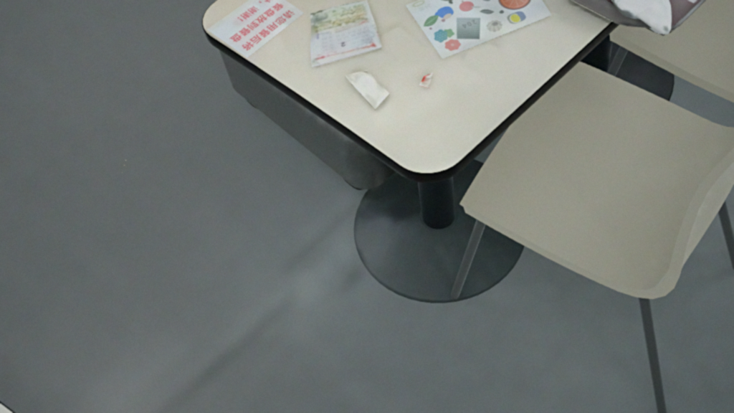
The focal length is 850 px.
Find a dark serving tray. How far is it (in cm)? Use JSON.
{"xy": [614, 14], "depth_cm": 138.5}
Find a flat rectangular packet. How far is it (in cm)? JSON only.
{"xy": [349, 20], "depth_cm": 147.5}
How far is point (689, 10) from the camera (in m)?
1.39
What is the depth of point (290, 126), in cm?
219.5
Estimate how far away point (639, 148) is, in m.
1.64
